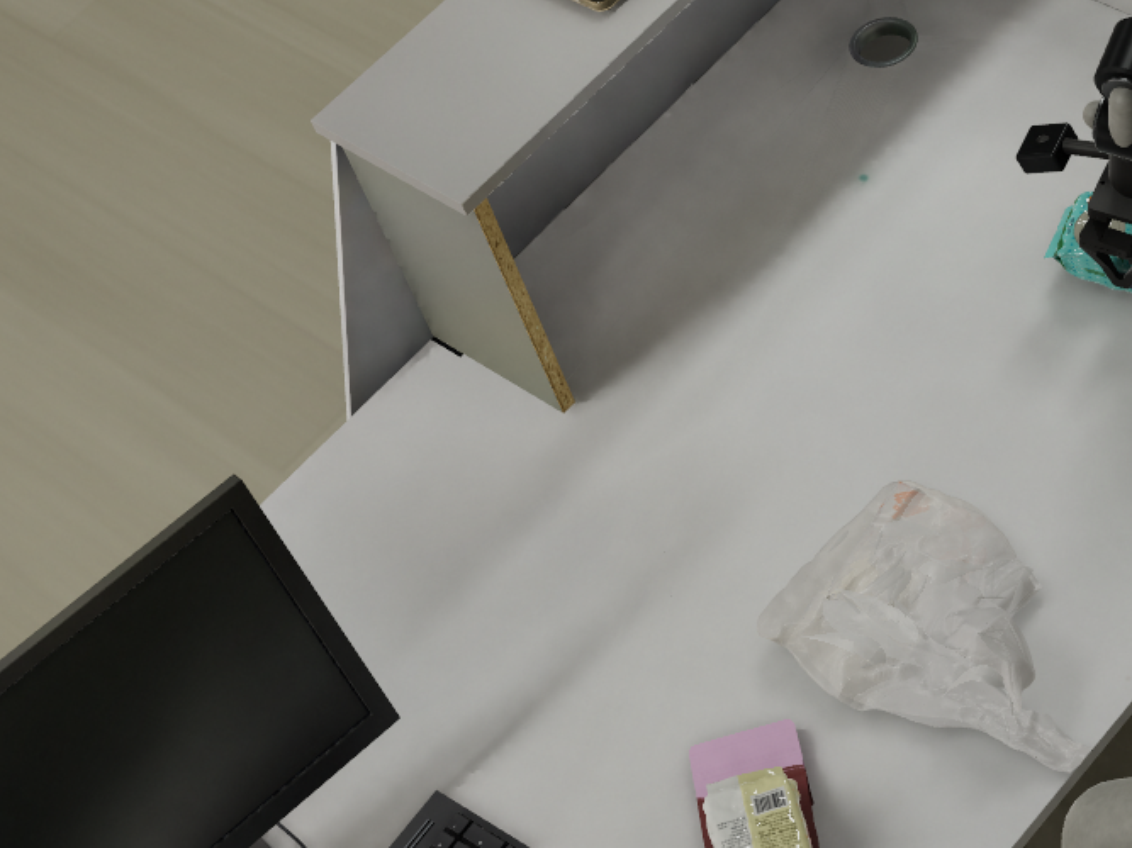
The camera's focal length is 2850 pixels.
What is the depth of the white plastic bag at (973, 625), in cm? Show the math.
Real size ≈ 16.8 cm
Opposite edges: (897, 715), (1025, 564)
Size in the image = √((1025 - 897)² + (715 - 564)²) = 198 px
Depth = focal length × real size / size in the image = 2850 × 16.8 / 198 = 241.8 cm
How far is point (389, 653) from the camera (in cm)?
246.5
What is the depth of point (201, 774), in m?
2.202
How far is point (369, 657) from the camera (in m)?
2.467
